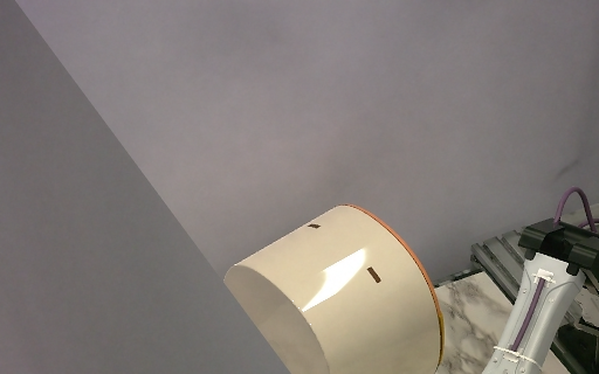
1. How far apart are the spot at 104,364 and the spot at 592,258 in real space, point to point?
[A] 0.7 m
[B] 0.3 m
A
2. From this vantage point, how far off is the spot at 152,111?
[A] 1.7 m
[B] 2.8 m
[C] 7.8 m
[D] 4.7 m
B
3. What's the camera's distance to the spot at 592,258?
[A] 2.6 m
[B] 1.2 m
A
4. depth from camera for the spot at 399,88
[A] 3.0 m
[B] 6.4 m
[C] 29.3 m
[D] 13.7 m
A
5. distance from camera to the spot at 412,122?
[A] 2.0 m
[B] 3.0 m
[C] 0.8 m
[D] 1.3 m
B
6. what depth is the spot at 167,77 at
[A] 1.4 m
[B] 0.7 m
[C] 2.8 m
C
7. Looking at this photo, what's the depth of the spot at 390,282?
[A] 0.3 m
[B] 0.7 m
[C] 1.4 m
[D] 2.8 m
D
